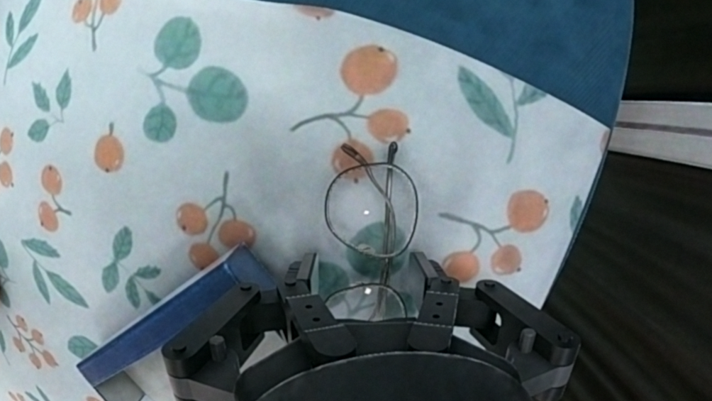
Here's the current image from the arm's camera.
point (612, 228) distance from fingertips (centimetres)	26.5
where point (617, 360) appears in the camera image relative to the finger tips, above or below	below
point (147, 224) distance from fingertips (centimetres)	13.4
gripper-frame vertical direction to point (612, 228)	down
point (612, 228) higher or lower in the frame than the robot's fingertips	higher
